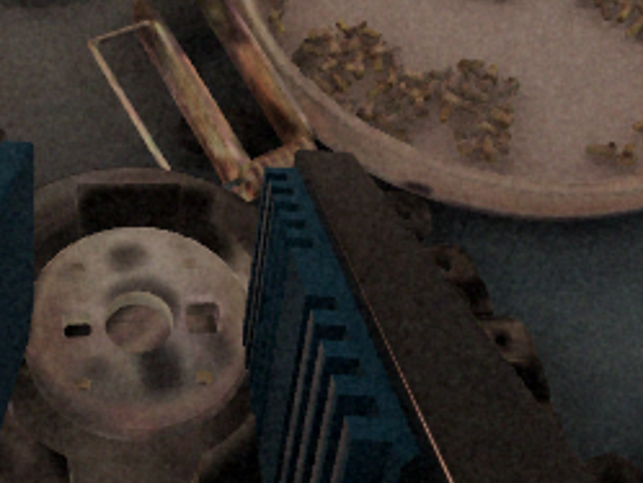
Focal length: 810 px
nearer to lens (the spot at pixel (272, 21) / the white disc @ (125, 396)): white disc @ (125, 396)
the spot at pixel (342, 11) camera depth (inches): 7.4
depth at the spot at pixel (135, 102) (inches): 6.6
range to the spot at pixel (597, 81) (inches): 7.5
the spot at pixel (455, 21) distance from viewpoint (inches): 7.5
